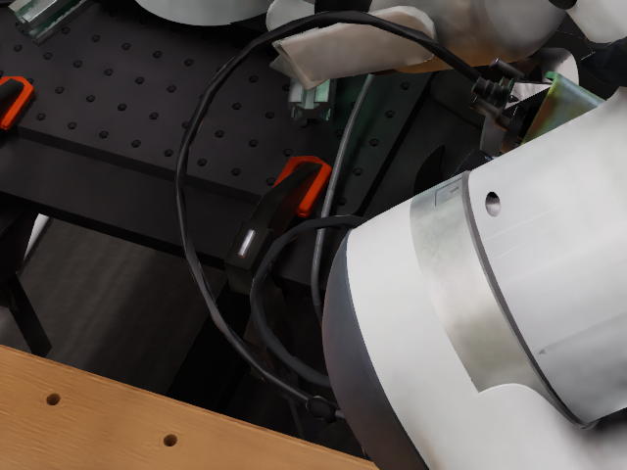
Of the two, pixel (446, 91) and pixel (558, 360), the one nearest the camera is pixel (558, 360).
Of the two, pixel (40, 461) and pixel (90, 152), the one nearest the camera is pixel (40, 461).
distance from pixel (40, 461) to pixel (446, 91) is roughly 36.1 centimeters
